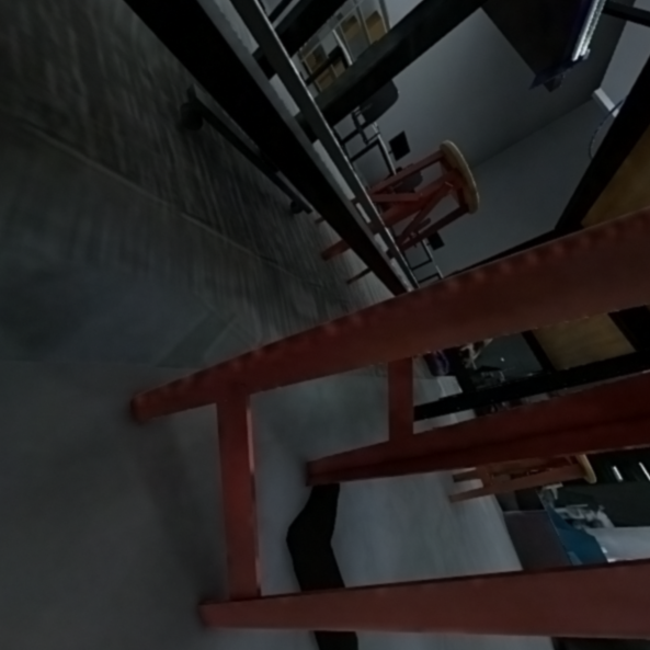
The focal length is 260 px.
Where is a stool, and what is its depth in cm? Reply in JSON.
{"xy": [457, 171], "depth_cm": 105.3}
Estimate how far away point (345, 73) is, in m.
0.722
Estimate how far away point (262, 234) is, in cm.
85.1
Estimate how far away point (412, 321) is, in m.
0.196
